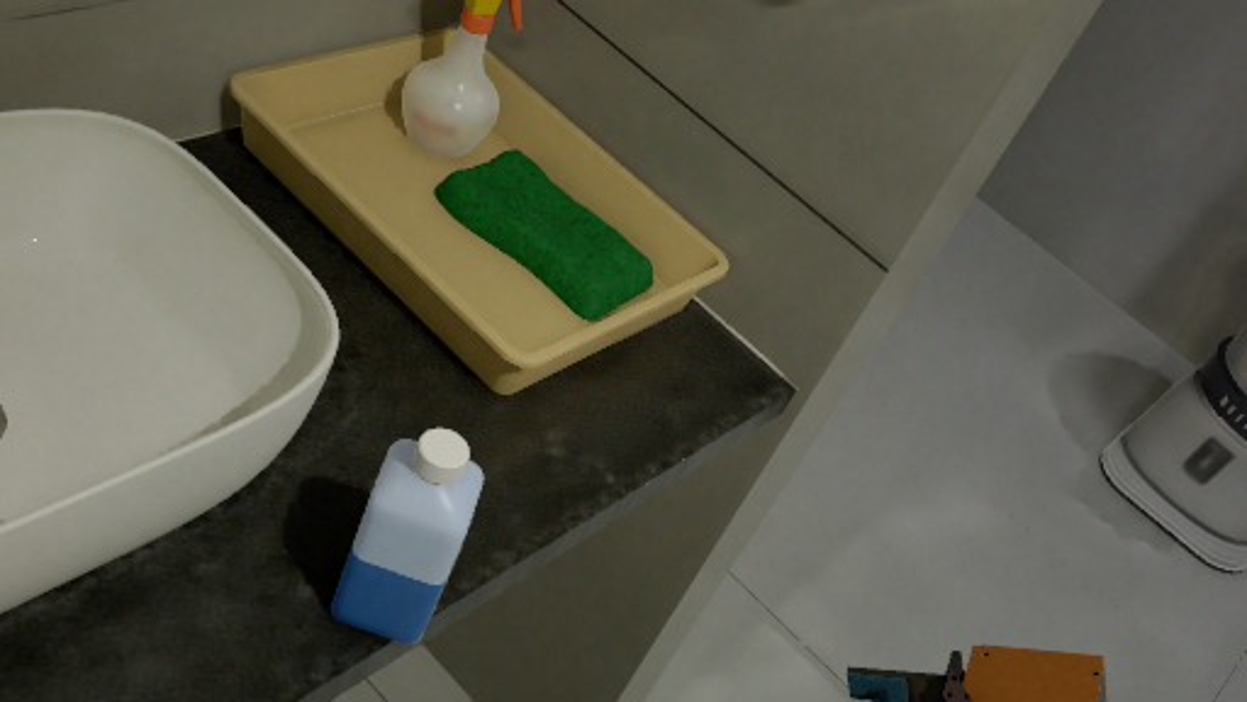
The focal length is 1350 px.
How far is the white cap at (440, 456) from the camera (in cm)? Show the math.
Actual span ≈ 3.4 cm
Edge pixels: (431, 480), (450, 431)
Apparent span = √((450 − 431)² + (480 − 431)²) = 53 px
Distance = focal length × actual span ÷ apparent span = 1350 × 3.4 ÷ 53 = 86.6 cm
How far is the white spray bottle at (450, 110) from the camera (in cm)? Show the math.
Actual span ≈ 10.6 cm
Edge pixels: (450, 46), (450, 155)
Apparent span = 155 − 46 = 109 px
Distance = focal length × actual span ÷ apparent span = 1350 × 10.6 ÷ 109 = 131.3 cm
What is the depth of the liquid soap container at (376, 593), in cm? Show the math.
Actual span ≈ 6.4 cm
Edge pixels: (360, 525), (455, 559)
Apparent span = √((455 − 360)² + (559 − 525)²) = 101 px
Distance = focal length × actual span ÷ apparent span = 1350 × 6.4 ÷ 101 = 85.5 cm
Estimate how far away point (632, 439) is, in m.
1.159
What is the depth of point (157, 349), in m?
1.013
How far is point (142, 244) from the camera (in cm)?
104.9
